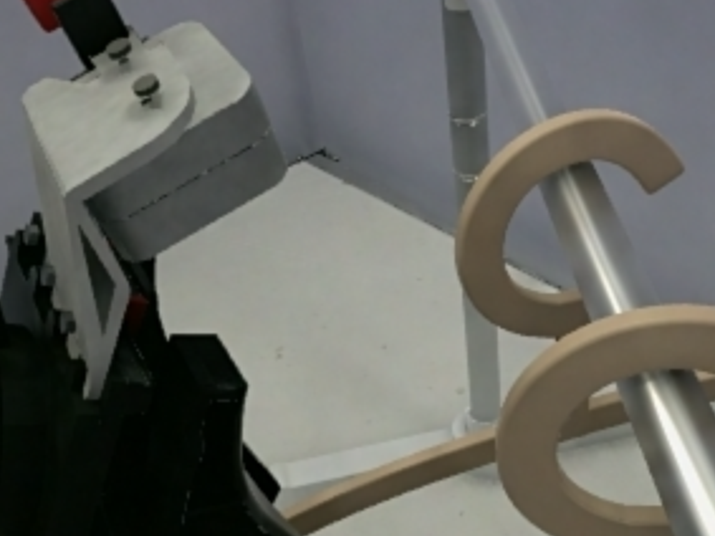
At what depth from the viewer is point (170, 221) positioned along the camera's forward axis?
213mm

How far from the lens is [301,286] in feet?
3.447

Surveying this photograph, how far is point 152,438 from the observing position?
0.246m

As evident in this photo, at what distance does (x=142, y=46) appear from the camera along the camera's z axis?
8.98 inches

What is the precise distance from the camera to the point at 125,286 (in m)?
0.212

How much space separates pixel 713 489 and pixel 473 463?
0.173 metres

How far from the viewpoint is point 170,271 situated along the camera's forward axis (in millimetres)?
1115

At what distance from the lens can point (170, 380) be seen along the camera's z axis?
0.766ft

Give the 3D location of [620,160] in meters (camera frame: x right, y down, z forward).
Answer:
(0.082, -0.033, 0.326)

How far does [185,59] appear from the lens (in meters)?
0.223

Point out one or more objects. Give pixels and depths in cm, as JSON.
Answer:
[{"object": "beige hanger", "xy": [650, 165], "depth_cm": 33.1}]

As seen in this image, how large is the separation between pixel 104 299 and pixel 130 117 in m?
0.039

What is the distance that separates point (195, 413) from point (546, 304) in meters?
0.159

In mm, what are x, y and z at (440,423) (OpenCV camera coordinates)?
(69, 130, 846)
